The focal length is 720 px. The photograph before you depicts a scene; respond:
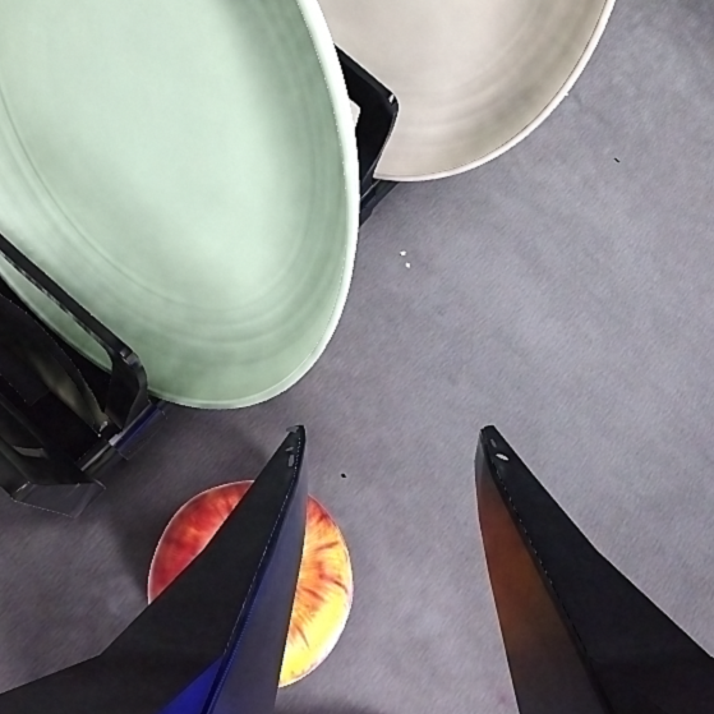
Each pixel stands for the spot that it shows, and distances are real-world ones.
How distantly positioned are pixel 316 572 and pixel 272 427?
3.39 inches

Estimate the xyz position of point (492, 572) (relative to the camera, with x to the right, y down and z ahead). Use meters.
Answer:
(0.025, 0.039, 0.130)

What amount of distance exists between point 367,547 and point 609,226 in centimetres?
19.6

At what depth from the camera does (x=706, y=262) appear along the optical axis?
356 millimetres

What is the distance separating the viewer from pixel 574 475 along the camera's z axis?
1.037ft

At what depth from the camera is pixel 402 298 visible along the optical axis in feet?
1.077

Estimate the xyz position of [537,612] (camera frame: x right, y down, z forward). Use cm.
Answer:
(2.7, 3.8, 10.6)

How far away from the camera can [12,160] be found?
0.280m

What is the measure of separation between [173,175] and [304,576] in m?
0.139

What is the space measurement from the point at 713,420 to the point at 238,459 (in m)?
0.219

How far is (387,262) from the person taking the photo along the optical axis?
1.089ft

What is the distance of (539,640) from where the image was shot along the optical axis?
10.6 centimetres

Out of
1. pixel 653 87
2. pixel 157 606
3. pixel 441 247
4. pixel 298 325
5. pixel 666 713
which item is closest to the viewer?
pixel 666 713

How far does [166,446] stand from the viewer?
11.64 inches

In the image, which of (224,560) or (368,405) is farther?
(368,405)

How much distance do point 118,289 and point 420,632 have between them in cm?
18.5

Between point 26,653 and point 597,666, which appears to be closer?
point 597,666

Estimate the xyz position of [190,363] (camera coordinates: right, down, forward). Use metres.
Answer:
(-0.063, 0.002, 0.274)

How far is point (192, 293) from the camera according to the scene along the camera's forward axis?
0.266 meters

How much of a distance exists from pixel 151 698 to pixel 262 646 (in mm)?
35

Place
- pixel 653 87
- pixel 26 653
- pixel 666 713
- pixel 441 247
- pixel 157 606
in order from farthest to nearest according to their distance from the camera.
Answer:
pixel 653 87
pixel 441 247
pixel 26 653
pixel 157 606
pixel 666 713

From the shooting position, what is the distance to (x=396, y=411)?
313 millimetres

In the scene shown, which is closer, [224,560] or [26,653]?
[224,560]
